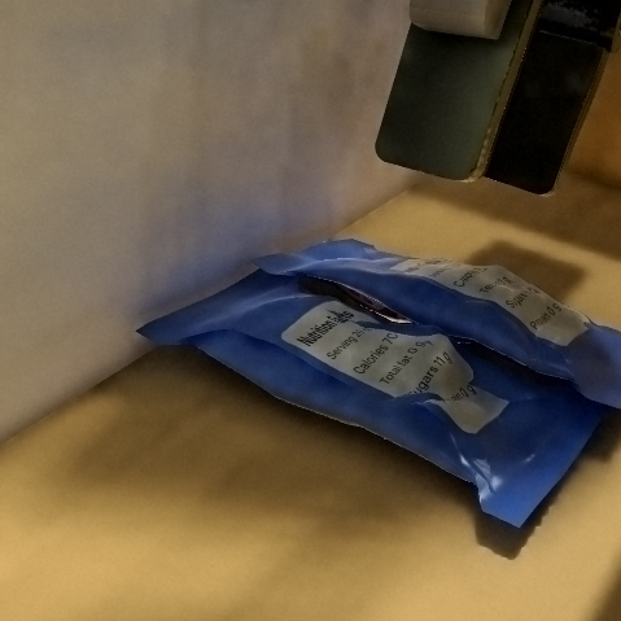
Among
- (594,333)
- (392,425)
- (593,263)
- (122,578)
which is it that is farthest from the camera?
(593,263)

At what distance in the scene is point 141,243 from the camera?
0.616 ft

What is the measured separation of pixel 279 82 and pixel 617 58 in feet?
0.425

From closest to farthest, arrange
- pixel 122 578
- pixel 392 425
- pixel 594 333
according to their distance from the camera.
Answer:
pixel 122 578
pixel 392 425
pixel 594 333

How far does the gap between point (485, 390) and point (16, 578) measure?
0.095m

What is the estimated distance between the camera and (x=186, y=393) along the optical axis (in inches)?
7.52

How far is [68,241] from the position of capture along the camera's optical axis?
0.558ft

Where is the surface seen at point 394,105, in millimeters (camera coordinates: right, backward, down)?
(17, -177, -41)

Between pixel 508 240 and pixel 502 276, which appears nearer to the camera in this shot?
pixel 502 276

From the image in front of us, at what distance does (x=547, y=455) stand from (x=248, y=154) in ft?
0.310

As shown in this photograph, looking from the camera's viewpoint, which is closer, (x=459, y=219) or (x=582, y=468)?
(x=582, y=468)

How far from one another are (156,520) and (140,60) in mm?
84

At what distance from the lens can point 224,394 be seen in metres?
0.191

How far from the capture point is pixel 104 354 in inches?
7.50

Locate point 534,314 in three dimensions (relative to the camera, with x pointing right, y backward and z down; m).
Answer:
(0.050, -0.200, 0.001)

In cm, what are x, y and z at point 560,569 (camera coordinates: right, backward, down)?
(4.3, -15.5, 4.5)

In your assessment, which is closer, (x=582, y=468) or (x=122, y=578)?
(x=122, y=578)

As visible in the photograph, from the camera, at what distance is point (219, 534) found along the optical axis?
158 millimetres

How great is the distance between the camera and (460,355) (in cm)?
19.1

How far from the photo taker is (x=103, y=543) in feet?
0.509

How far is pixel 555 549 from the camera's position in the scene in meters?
0.159

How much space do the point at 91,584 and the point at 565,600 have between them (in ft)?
0.256

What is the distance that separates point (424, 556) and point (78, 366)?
0.080 metres
